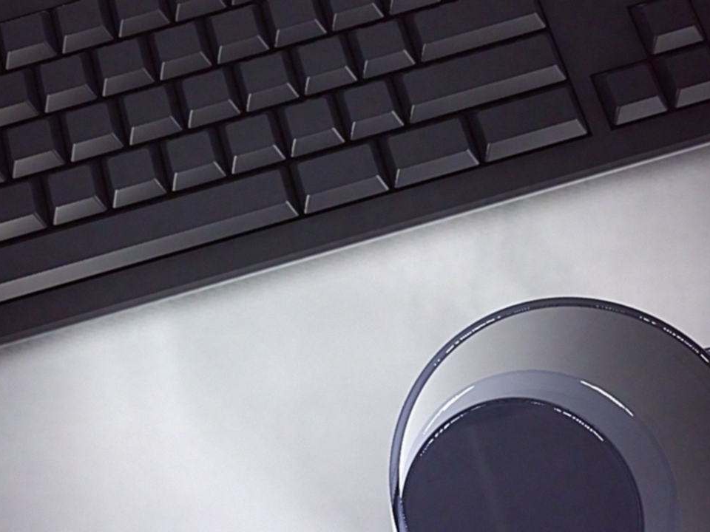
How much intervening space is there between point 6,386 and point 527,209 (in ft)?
0.555

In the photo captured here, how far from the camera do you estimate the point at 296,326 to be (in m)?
0.313

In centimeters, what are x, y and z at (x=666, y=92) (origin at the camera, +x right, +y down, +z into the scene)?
(9.3, -5.2, 31.1)

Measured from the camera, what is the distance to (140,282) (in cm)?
30.2

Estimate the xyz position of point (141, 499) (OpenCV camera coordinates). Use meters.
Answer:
(-0.062, 0.068, 0.298)

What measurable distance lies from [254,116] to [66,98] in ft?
0.195

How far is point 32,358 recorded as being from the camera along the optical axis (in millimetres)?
312

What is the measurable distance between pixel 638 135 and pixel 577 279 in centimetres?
4.7

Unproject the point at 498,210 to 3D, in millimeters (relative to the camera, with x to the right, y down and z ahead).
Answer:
(45, -17, 324)

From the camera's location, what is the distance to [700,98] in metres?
0.309

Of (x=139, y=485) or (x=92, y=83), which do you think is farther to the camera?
(x=92, y=83)

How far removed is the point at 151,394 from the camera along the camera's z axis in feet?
1.009

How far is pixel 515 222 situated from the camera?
322mm

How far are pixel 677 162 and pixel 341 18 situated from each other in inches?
4.53

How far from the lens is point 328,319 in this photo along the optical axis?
314 mm

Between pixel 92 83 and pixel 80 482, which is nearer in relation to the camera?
pixel 80 482

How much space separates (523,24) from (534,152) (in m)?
0.042

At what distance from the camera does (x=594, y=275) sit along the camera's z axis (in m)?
0.316

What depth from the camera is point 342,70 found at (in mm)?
315

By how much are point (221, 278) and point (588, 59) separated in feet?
0.426
